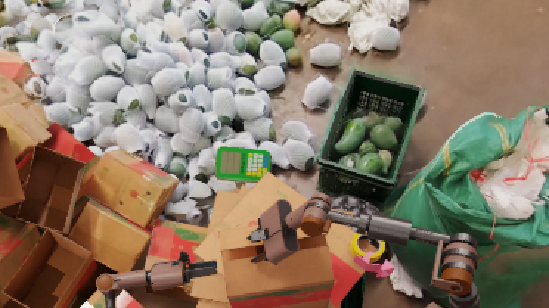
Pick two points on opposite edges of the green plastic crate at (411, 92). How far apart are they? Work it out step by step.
Physical size ≈ 35.3 cm
Edges: (330, 127), (405, 150)
Size in pixels = √((405 - 330)² + (150 - 127)²) = 78 px
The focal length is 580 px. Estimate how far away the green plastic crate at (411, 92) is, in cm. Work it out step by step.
Depth = focal length × physical size / size in pixels = 580 × 35.3 / 78 = 262.5 cm
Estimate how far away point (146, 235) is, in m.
2.47
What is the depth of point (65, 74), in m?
2.75
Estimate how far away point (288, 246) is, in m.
1.45
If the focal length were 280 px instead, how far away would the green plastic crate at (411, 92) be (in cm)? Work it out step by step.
Depth = focal length × physical size / size in pixels = 280 × 35.3 / 78 = 126.7 cm
